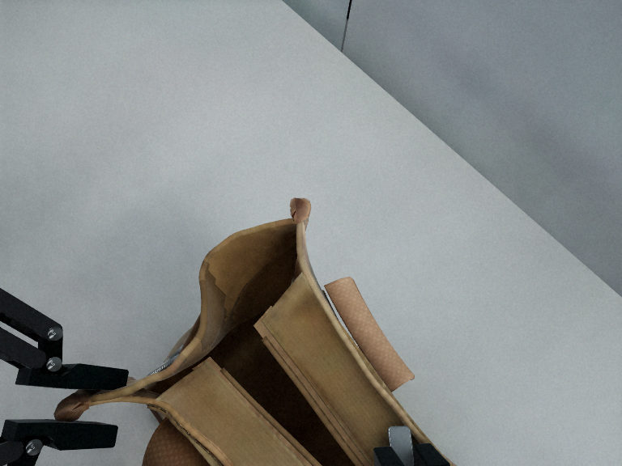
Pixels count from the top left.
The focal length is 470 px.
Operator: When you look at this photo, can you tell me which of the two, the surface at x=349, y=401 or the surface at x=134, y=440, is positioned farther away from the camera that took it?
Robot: The surface at x=134, y=440
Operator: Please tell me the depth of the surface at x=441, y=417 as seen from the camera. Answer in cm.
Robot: 36.9 centimetres
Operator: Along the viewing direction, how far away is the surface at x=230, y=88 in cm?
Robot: 45.9 centimetres
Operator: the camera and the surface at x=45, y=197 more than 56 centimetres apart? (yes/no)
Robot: No
